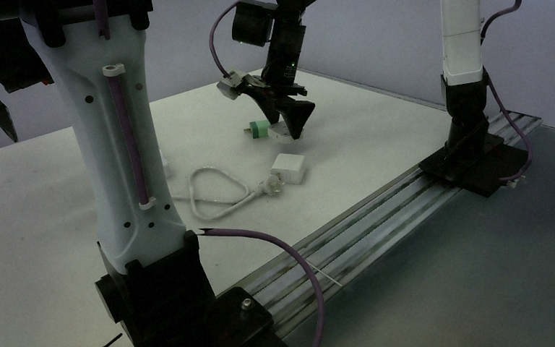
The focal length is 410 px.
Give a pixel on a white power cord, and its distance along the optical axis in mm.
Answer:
[270, 182], 691 mm

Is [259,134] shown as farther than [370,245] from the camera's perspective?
Yes

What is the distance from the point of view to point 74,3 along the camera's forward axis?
0.238m

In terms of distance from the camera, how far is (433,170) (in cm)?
71.0

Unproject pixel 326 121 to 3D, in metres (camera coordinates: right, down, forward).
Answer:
(0.116, -0.124, 0.961)

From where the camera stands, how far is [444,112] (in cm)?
97.4

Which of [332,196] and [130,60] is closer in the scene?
[130,60]

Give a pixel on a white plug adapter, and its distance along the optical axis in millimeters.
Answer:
(280,127), 811 millimeters

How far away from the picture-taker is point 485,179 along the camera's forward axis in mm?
687

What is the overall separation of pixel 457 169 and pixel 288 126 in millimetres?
307

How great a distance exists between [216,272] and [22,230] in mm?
344

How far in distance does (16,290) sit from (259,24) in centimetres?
53.6

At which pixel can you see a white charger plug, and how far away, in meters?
(290,163), 0.734 meters

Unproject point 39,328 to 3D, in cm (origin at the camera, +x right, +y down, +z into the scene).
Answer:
(-28.6, 18.6, 48.6)

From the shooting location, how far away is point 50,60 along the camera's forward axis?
0.238 m

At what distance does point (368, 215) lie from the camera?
643 mm

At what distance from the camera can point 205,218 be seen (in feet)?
2.125

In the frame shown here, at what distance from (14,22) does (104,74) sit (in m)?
0.305

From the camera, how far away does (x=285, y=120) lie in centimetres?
74.3

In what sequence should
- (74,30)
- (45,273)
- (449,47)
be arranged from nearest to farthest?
(74,30) < (45,273) < (449,47)
